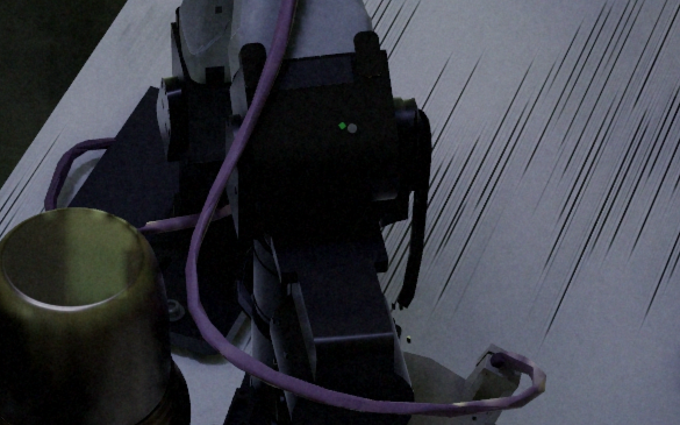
Could you estimate how far the spot at pixel column 493, row 331 is from the camera? Round it.
~1.7 m.
Of the two, the spot at pixel column 281, row 76 and the spot at pixel column 609, row 164, which one is farther back?
The spot at pixel column 609, row 164.
From where the camera sits, does the spot at pixel column 541, row 404 lie nearer than the spot at pixel column 49, row 8?
Yes.
What's the range from the camera to the spot at pixel column 603, row 59? Round it.
~1.8 m.
distance camera the spot at pixel column 241, row 190
Round it.
~1.3 m.
Straight-line distance, the spot at pixel column 609, row 164 to the spot at pixel column 603, row 59? Round it.
~0.1 m.
